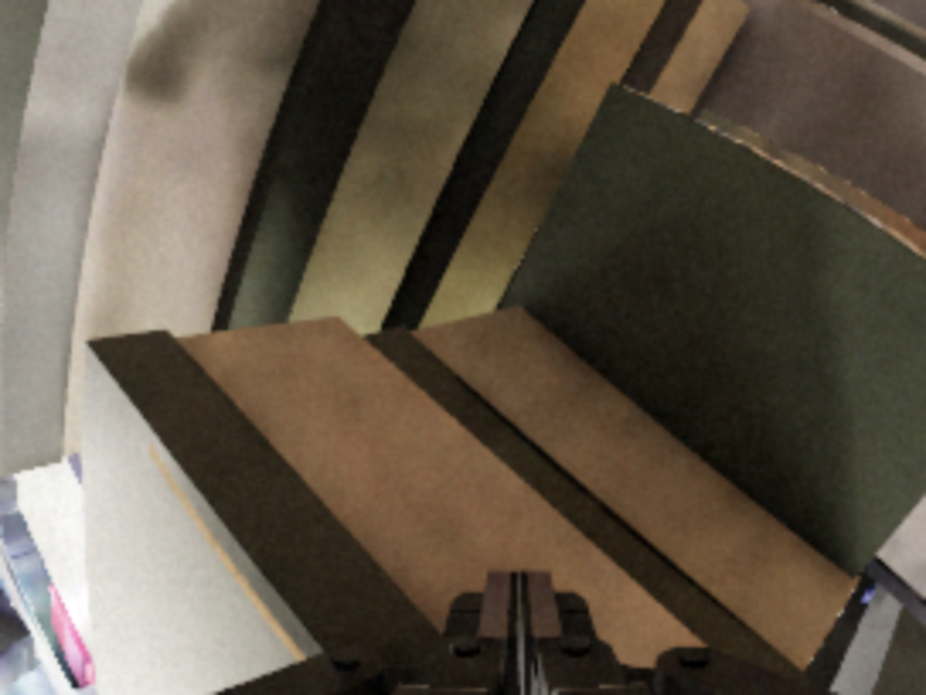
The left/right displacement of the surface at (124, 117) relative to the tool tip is 6.2 in to the left.
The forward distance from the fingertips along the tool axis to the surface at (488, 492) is 3.1 in.
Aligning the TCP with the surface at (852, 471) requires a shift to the right.
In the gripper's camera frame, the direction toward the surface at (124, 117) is up.
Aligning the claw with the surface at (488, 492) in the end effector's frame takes 0.4 in to the left and 0.4 in up.
